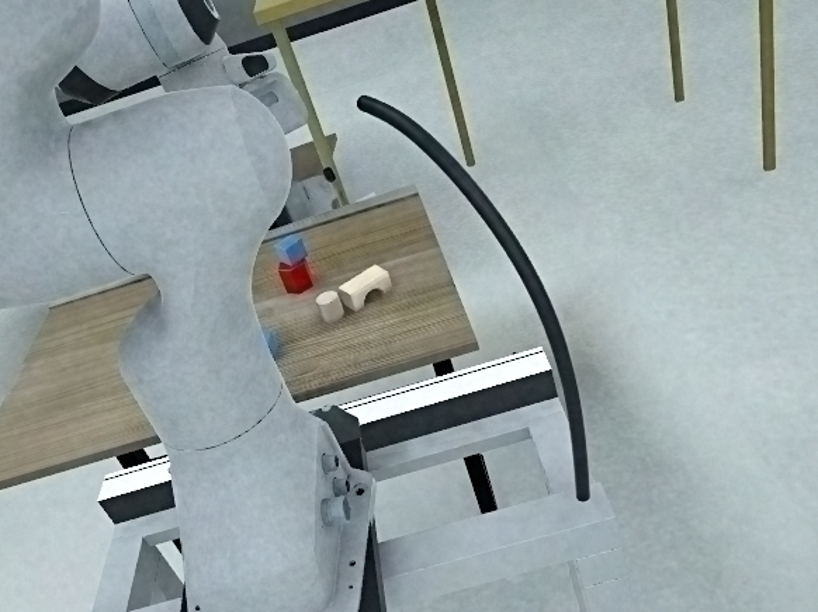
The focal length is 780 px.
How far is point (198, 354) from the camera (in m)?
0.558
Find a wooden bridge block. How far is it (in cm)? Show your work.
Position in the image: (371, 281)
Opposite edges: (343, 301), (387, 274)
Apparent size = √((387 − 343)² + (301 − 274)²) = 52 px
Physical size ≈ 6.7 cm
Distance from the camera = focal length × physical size / apparent size = 780 × 6.7 / 52 = 100.5 cm
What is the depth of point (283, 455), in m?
0.622
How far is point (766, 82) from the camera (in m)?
2.175
